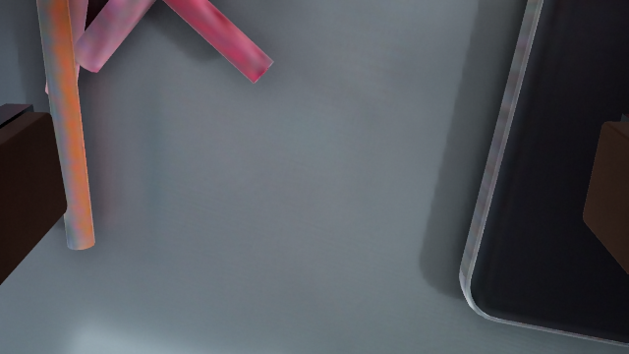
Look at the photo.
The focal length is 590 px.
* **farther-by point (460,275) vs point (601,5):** 3.0 centimeters
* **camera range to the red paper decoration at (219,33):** 16.1 centimeters
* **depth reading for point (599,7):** 16.2 centimeters
